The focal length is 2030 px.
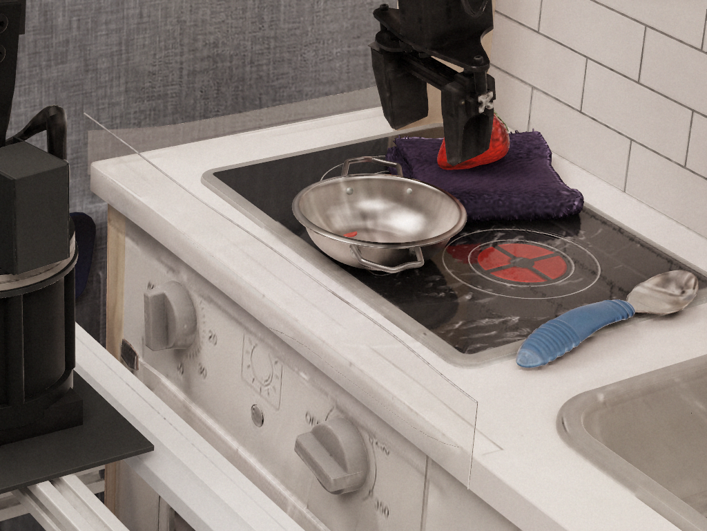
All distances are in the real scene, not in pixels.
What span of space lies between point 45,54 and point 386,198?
0.878ft

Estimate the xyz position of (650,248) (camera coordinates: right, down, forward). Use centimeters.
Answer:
(17.5, -1.0, 119.7)

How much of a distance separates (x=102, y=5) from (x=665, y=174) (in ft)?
1.253

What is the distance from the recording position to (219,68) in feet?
4.588

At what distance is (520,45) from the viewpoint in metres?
1.338

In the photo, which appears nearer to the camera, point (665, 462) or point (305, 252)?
point (665, 462)

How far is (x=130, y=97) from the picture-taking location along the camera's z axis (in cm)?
136.6

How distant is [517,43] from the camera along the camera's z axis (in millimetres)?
1340

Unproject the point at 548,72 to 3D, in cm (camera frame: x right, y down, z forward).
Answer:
(12.7, -12.5, 131.9)

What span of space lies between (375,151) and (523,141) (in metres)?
0.094

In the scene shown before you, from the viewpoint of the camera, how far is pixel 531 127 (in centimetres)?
134.6

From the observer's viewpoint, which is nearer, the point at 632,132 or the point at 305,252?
the point at 305,252

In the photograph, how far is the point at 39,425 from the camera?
0.961 m

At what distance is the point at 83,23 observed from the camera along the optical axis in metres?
1.323

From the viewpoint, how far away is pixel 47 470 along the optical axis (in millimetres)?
936

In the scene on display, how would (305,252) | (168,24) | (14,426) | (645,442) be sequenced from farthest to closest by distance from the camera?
(168,24) → (305,252) → (645,442) → (14,426)

